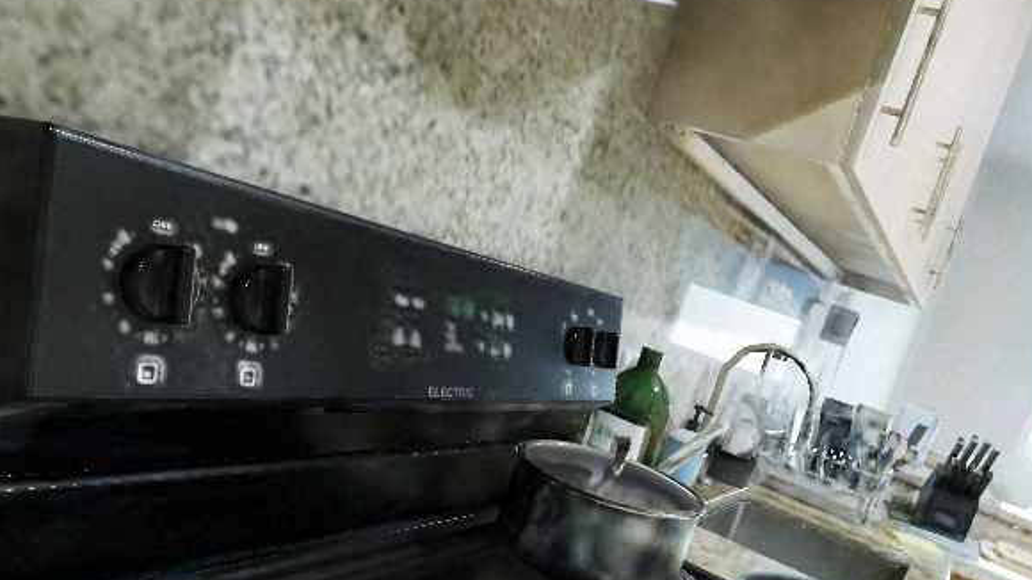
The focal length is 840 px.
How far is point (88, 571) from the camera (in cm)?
52.9
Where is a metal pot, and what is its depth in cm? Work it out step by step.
Pixel: (580, 539)
Edge pixels: (503, 500), (681, 562)
Size in the image = √((681 − 503)² + (562 − 500)²) = 188 px
True size ≈ 19.6 cm
Depth = focal length × true size ÷ size in the image = 840 × 19.6 ÷ 188 = 87.6 cm
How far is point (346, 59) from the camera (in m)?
0.67
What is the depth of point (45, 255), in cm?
43.4
